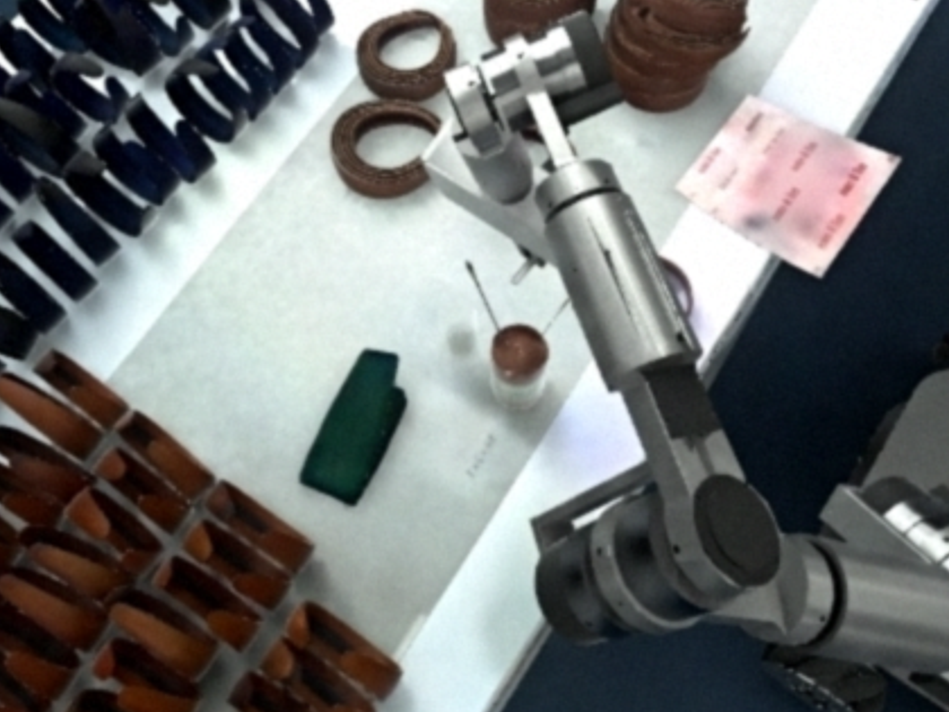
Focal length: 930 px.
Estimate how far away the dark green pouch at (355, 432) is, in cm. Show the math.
Actual span ≈ 18.5 cm
Endpoints: (325, 494), (396, 352)
Span in the image = √((396 − 325)² + (494 − 352)²) = 159 px
Distance from the camera = focal length × actual span ÷ span in the image = 930 × 18.5 ÷ 159 = 108.2 cm
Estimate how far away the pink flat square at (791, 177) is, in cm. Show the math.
Actual span ≈ 21.0 cm
Endpoints: (720, 130), (858, 222)
Span in the image = √((858 − 720)² + (222 − 130)²) = 166 px
Distance from the camera = focal length × actual span ÷ span in the image = 930 × 21.0 ÷ 166 = 117.7 cm
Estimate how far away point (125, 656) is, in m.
1.002
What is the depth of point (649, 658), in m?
1.650
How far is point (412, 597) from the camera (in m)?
1.030
